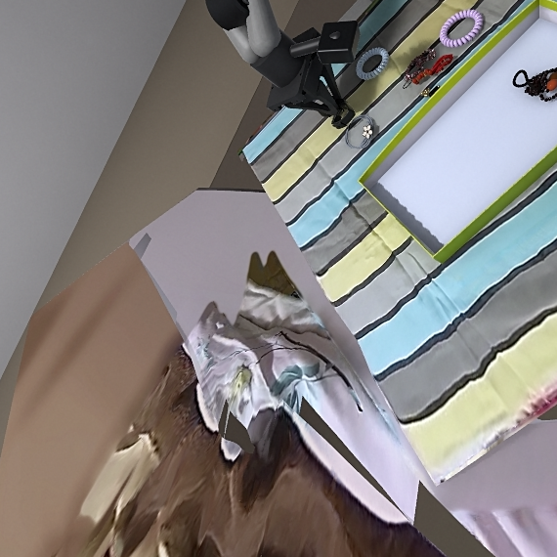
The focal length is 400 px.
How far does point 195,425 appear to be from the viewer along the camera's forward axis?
2.128 ft

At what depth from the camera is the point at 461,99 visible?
1.571ft

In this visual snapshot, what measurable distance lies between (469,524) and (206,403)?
403mm

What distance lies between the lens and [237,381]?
62.8 centimetres

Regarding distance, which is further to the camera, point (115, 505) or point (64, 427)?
point (64, 427)

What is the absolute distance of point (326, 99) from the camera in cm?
52.5

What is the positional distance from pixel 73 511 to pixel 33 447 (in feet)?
0.664

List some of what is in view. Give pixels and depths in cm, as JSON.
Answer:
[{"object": "shallow open box", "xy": [444, 183], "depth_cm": 46.7}, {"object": "dark beaded accessory", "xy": [532, 91], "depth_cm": 41.6}, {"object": "purple spiral hair tie", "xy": [476, 17], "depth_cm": 48.8}]

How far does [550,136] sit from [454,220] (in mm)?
129

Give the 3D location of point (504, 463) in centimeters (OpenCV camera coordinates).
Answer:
(22.6, 18.4, 39.8)

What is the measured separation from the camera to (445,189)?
46.4cm

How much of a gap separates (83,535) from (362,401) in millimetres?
547

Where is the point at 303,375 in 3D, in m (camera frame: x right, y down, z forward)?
(0.037, 0.138, 0.580)

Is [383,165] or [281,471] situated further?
[281,471]

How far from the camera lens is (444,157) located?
1.557 ft

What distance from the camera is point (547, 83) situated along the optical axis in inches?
16.03

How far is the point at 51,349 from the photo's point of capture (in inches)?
39.29
